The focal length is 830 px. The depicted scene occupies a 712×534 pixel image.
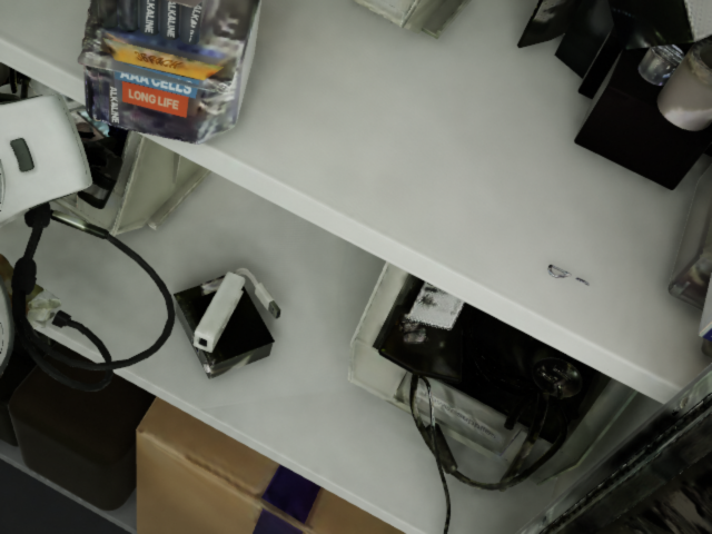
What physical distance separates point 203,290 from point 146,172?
11.8cm

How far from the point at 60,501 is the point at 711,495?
1317 mm

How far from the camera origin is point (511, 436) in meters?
0.681

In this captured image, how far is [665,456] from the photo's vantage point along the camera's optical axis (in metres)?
0.404

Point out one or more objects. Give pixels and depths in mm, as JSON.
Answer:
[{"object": "small black box", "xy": [239, 339], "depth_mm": 727}]

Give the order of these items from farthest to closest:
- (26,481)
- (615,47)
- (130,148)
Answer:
(26,481) → (130,148) → (615,47)

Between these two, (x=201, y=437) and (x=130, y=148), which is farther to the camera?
(x=201, y=437)

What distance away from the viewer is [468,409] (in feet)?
2.239

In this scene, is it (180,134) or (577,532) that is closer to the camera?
(180,134)

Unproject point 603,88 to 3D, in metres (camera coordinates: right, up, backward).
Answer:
(0.150, 0.108, -0.504)

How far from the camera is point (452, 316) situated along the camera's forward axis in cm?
65.8

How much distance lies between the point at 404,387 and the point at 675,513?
290mm

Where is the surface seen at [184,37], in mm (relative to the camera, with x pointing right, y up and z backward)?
(-88, 118, -426)

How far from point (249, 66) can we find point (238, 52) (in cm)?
5.3

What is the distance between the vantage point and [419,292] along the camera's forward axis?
68.2cm

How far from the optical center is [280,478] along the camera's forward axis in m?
0.809

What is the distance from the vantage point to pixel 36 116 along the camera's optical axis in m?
0.522

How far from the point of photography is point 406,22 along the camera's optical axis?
496 millimetres
